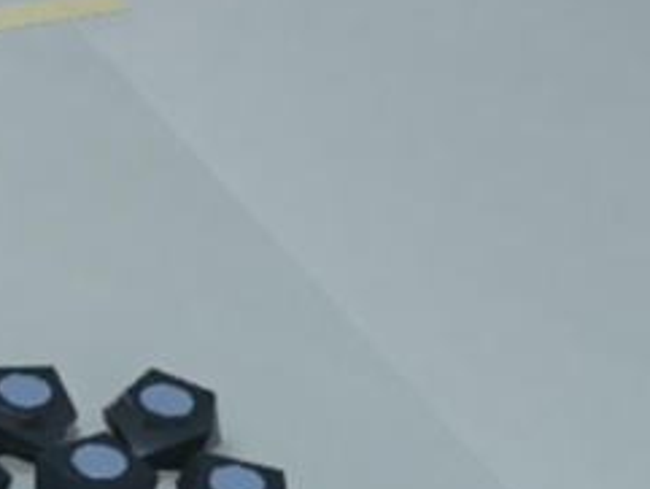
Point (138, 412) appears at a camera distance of 1020 millimetres.
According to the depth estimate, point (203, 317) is 1080 millimetres from the camera.
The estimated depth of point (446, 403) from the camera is 1066 millimetres.
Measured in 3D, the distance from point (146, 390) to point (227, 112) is 159 millimetres.
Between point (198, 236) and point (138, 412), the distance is 102 millimetres.
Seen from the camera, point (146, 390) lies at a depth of 1028 millimetres.
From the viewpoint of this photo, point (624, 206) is 1159 millimetres away.
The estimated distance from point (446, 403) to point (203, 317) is 67 millimetres.
